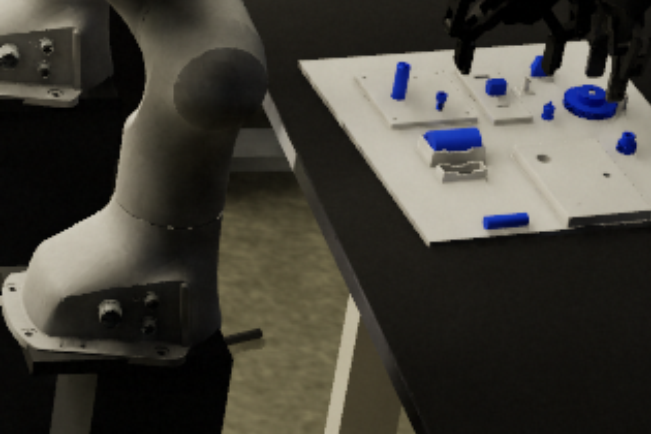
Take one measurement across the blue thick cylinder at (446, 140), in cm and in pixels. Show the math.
True size ≈ 6.1 cm
Endpoints: (428, 142), (481, 137)
Apparent size = sqrt((481 - 428)^2 + (142 - 137)^2) = 53 px
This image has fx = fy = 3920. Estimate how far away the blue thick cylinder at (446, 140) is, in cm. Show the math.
Distance = focal length * true size / apparent size = 3920 * 6.1 / 53 = 451.2 cm
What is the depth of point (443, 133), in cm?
435.1
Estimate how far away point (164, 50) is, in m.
3.745
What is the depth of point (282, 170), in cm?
586.8
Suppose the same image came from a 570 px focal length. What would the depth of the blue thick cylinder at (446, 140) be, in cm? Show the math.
Distance = focal length * true size / apparent size = 570 * 6.1 / 53 = 65.6 cm
